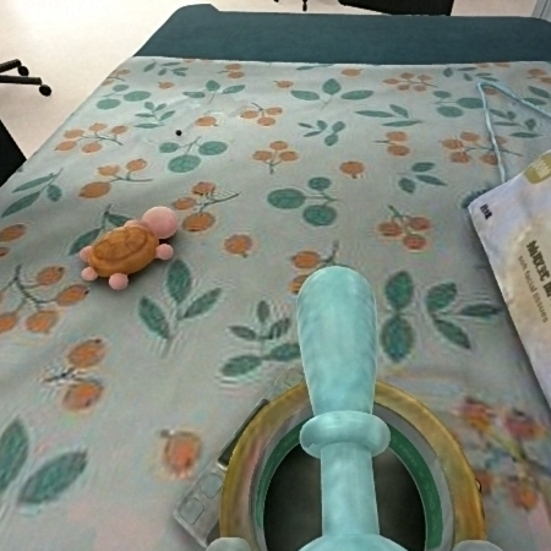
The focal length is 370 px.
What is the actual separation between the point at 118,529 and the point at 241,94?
1.601ft

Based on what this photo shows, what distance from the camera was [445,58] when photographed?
21.92 inches

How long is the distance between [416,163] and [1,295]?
391 millimetres

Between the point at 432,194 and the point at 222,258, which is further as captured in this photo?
the point at 432,194

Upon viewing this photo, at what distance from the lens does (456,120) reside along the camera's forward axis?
1.423 feet

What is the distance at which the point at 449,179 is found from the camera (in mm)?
361

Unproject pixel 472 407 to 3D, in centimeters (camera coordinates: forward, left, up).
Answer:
(21.5, -12.1, -8.0)

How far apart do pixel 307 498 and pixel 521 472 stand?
0.392 feet

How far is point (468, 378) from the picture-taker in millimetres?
227

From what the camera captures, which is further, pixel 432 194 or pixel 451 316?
pixel 432 194

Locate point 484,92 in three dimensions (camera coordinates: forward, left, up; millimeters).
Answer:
(476, -281, 246)

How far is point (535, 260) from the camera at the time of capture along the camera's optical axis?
0.769ft

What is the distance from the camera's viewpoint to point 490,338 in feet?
0.800

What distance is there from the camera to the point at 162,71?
1.877 ft

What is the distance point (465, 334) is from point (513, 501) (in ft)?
0.332

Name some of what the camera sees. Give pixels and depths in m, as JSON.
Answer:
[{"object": "toy turtle", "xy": [130, 247], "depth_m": 0.297}]

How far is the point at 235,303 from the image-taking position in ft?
0.926

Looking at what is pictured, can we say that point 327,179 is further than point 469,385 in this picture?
Yes
